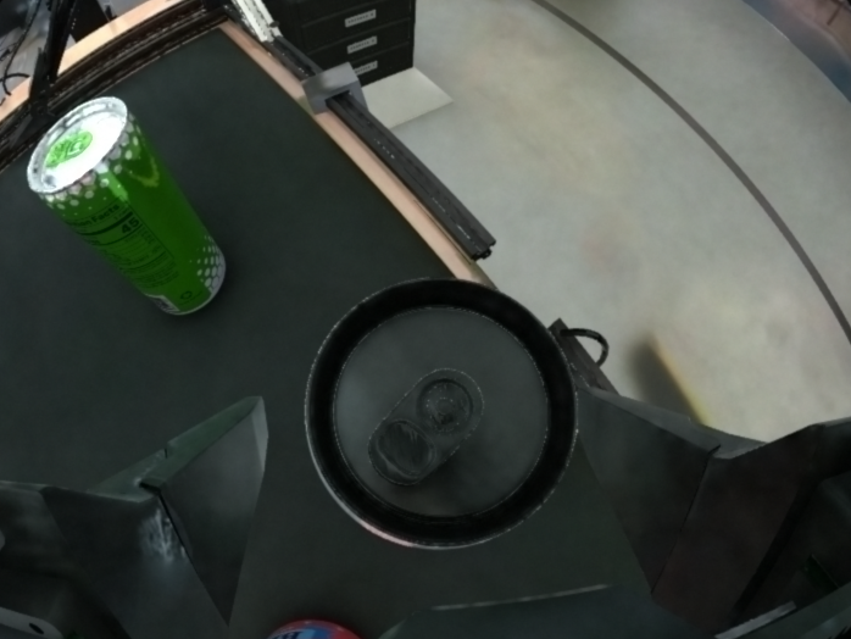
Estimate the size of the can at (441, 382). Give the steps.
Physical span ≈ 5.5 cm
Opposite edges: (441, 276), (441, 549)
Apparent span = 549 − 276 = 273 px
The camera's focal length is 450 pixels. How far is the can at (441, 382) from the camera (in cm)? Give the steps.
Depth = focal length × physical span ÷ apparent span = 450 × 5.5 ÷ 273 = 9.1 cm
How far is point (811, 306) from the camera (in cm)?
120.8
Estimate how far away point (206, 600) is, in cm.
6.9
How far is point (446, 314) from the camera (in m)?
0.093
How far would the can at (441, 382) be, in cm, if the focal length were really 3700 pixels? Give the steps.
Depth = focal length × physical span ÷ apparent span = 3700 × 5.5 ÷ 273 = 74.5 cm
